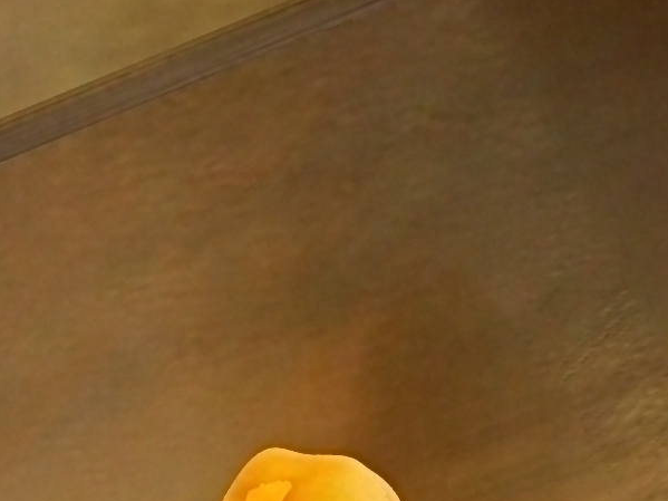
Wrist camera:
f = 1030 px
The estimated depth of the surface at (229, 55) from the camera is 8.2 centimeters.
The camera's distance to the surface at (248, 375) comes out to 20.0 centimeters.
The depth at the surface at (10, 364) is 19.9 centimeters.
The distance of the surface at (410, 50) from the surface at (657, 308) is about 6.9 centimeters.
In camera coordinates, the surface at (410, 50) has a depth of 19.9 centimeters.
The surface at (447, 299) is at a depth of 20.0 centimeters.
